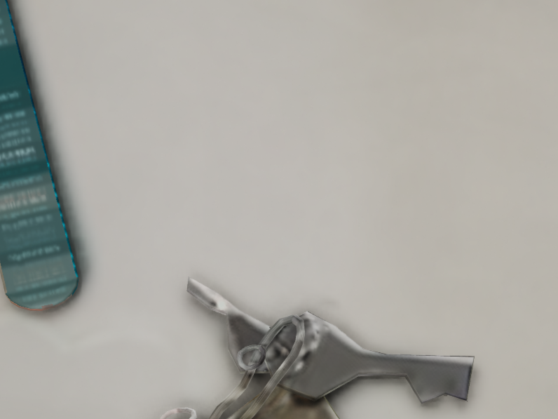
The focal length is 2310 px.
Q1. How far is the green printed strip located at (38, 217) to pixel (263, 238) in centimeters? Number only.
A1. 4.9

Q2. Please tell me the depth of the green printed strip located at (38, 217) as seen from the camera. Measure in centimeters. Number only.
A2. 49.7

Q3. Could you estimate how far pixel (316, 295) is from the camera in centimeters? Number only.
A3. 49.4

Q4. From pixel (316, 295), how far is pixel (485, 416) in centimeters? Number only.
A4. 4.5

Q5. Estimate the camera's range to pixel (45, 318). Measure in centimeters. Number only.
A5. 48.9

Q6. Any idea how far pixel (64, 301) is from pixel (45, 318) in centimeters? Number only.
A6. 0.5

